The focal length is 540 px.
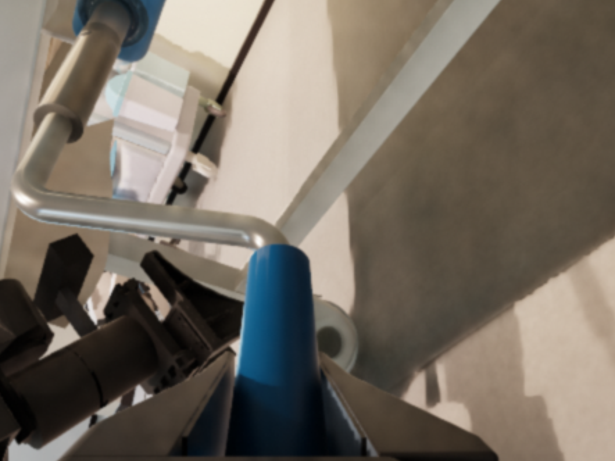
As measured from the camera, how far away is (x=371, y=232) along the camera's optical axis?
2.747 ft

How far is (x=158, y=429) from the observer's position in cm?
9.8

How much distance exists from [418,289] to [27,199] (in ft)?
1.846

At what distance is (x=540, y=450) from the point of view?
458 mm

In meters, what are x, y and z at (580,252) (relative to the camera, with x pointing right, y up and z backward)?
(0.239, -0.019, -0.488)

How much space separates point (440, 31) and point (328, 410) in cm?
37.4

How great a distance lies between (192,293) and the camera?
17.92 inches

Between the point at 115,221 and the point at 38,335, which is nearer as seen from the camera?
the point at 115,221

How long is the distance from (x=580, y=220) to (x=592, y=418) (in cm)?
17.2

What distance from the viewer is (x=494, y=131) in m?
0.650

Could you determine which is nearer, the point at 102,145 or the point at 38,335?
the point at 38,335

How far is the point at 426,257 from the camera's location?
68.8 centimetres

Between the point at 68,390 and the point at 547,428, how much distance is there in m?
0.383

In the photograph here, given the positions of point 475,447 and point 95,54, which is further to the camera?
point 95,54

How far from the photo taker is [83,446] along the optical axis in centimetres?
9.0

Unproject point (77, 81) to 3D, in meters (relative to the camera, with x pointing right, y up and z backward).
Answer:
(-0.096, 0.062, -0.218)

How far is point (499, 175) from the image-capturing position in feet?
2.026
